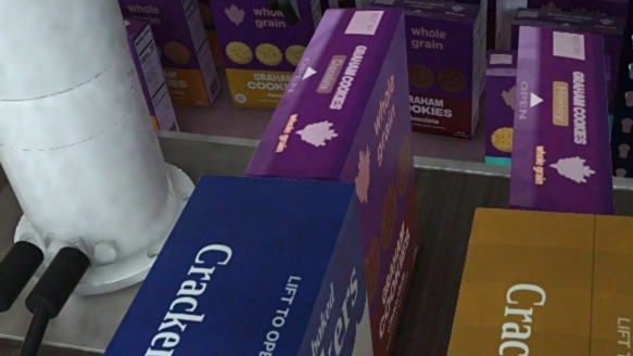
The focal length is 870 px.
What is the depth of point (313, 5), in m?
1.140
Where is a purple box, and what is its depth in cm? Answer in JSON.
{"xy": [571, 96], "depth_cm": 43.0}
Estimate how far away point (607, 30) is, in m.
1.022
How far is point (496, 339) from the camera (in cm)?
29.0
